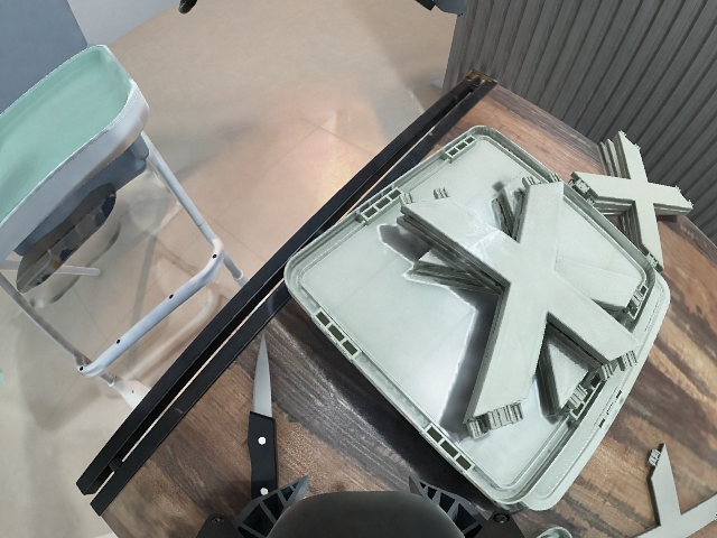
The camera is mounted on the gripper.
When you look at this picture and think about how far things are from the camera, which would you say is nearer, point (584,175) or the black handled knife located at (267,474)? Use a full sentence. In the comparison between point (584,175) and the black handled knife located at (267,474), the closer to the camera is the black handled knife located at (267,474).
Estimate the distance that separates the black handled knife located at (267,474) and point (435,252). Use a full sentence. Point (435,252) lies at a distance from the black handled knife located at (267,474) of about 0.211 meters.
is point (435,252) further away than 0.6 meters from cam no
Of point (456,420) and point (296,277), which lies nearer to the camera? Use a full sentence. From the camera's viewpoint, the closer of point (456,420) and point (296,277) is point (456,420).
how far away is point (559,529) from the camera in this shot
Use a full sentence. Along the camera's viewing axis, point (559,529) is 0.217 meters out.
